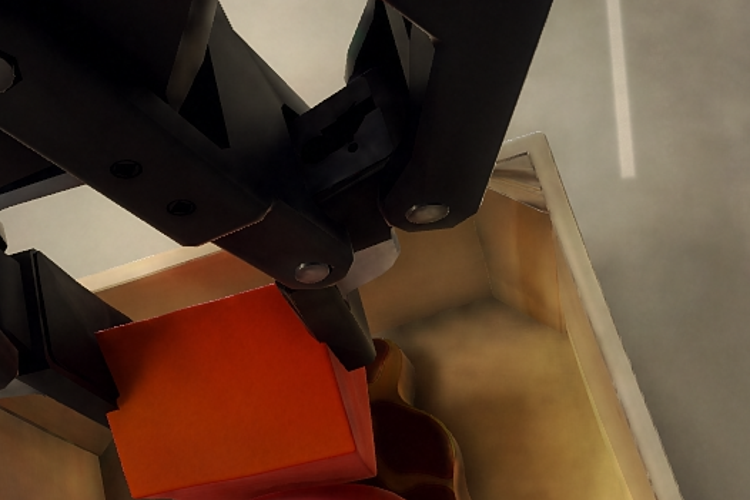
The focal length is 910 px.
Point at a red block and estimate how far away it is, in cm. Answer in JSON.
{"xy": [213, 395], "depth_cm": 15.8}
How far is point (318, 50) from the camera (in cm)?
28.0
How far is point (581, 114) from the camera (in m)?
0.260
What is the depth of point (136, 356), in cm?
15.6
